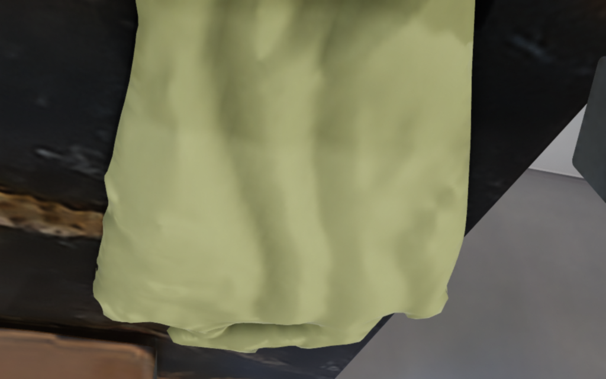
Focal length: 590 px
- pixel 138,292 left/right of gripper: Left
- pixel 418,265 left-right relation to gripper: Right
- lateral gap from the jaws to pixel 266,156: 4 mm left
